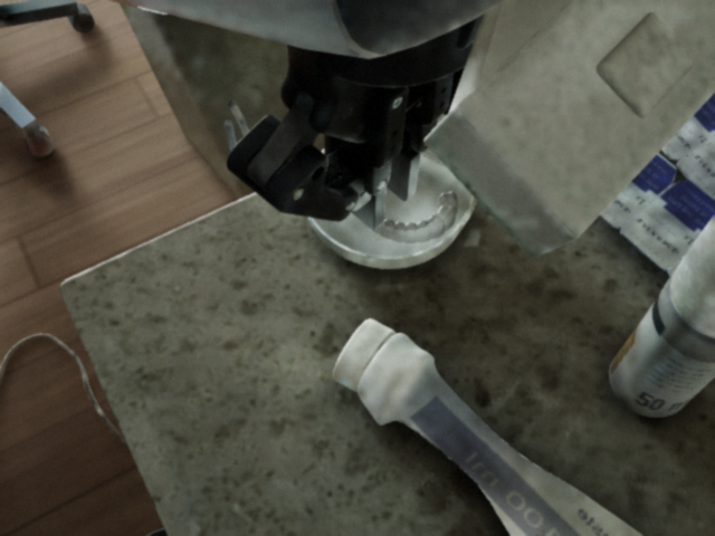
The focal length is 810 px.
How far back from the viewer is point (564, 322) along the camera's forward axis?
36.9 cm

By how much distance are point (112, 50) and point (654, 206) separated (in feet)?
4.95

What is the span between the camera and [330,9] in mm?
72

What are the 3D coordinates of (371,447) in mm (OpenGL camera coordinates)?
(6, -75, -340)

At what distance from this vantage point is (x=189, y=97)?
3.880ft

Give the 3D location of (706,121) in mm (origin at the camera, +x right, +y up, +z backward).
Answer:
(175, 73, -405)

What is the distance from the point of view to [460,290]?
0.38 m

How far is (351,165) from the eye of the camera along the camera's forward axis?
31.9 cm

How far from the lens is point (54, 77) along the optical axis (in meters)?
1.64

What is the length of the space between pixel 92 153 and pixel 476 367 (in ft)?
4.39

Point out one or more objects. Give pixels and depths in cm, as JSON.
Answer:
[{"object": "small bottle", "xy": [668, 379], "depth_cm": 31.0}, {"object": "toothpaste tube", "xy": [431, 407], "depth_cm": 33.4}, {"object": "clear aligner", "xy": [423, 229], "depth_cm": 38.0}]

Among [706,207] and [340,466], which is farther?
[706,207]

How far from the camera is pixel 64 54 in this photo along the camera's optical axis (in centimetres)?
167.6

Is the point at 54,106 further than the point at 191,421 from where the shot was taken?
Yes

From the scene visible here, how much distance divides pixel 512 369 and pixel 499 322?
0.076ft

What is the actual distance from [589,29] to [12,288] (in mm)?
1384

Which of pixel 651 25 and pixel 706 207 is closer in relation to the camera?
pixel 651 25

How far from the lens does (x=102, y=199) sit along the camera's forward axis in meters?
1.49
